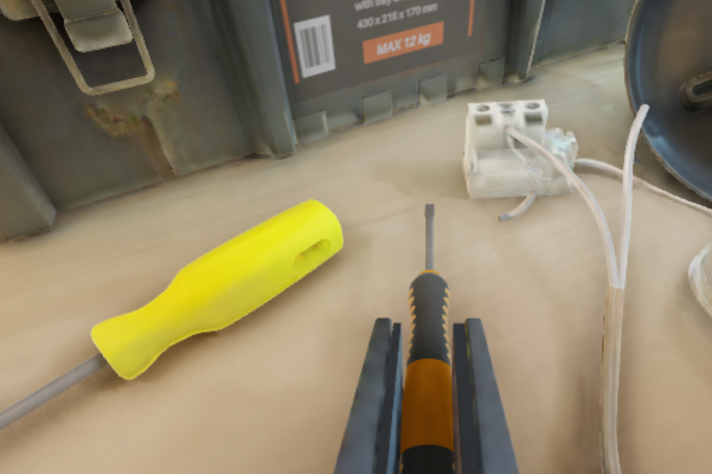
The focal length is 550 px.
Q1. left/right distance from the fingertips to the white wire at (711, 213)
Tell me briefly.
A1. 0.12 m right, approximately.

Q2. Would moving the gripper 0.07 m in its pointing direction leave it still before the white wire at (711, 213)? Return a boolean.
A2. True

Q3. How deep is the yellow screwdriver at (227, 267) relative to the fingertips, in the gripper's pointing direction? Tell me briefly.
A3. Close to 0.04 m.

Q4. To grab the yellow screwdriver at (227, 267), do I steer left or right? Tell me briefly.
A4. left

